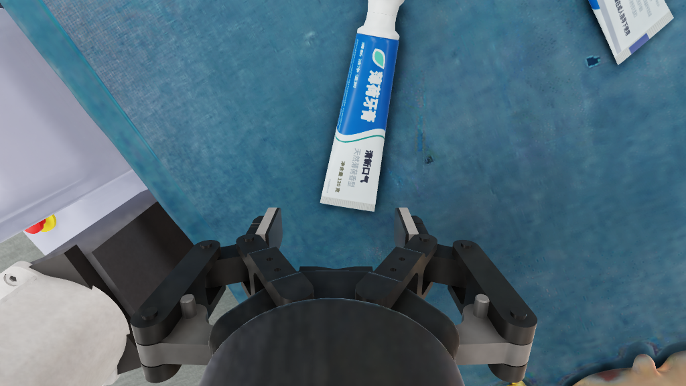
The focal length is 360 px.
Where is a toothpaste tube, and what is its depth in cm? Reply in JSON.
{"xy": [358, 174], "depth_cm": 36.3}
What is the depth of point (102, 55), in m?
0.34
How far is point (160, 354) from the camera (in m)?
0.12
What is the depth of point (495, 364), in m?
0.13
